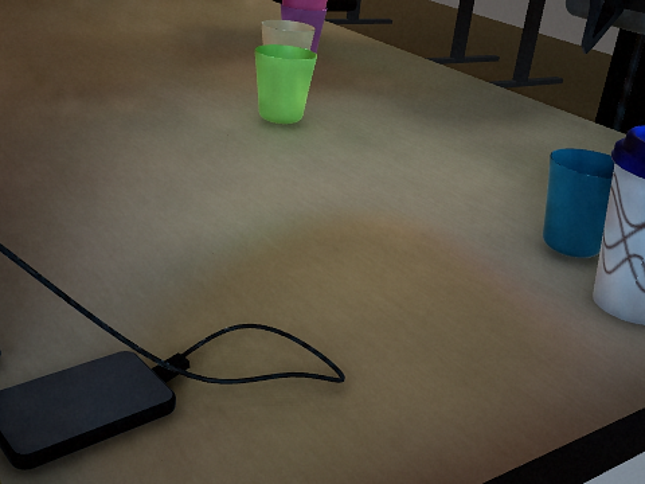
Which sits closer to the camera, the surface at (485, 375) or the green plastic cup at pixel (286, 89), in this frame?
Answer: the surface at (485, 375)
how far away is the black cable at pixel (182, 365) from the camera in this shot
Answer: about 48.3cm
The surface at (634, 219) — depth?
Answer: about 57.6cm
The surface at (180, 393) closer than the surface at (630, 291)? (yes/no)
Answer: yes
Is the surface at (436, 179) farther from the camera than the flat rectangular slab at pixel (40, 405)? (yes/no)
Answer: yes
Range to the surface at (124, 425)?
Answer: about 43.5cm
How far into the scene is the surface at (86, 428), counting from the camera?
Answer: about 42.4cm
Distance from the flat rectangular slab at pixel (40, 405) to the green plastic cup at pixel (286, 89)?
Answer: about 59.0cm
